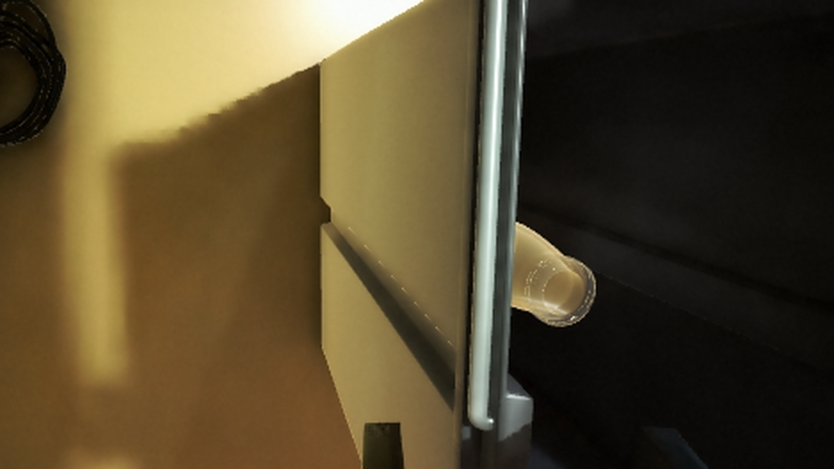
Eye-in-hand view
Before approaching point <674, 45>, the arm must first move 9.6 centimeters to the right and 8.9 centimeters up.
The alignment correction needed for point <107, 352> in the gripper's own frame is 19.5 centimeters to the left and 9.2 centimeters down.
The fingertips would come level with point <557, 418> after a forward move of 26.2 centimeters.
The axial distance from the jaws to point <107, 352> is 33.9 centimeters.
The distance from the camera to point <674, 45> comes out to 34.1 centimeters.
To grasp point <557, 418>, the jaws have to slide right.
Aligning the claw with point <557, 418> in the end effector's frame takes 7.1 centimeters to the right and 10.3 centimeters down.
